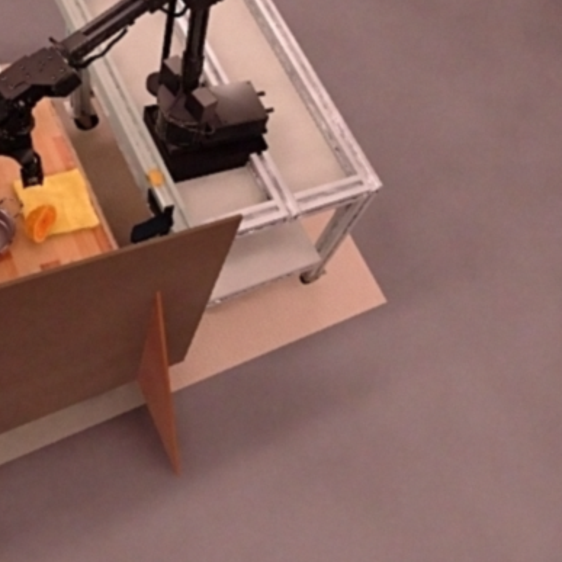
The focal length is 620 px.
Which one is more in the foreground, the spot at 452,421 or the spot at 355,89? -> spot at 452,421
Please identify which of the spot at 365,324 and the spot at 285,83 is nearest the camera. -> spot at 285,83
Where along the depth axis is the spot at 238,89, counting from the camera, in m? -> 1.16
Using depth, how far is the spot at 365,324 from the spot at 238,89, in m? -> 0.77
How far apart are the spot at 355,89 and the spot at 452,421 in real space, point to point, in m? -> 1.12
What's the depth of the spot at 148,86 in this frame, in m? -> 1.24
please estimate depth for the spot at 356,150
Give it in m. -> 1.27
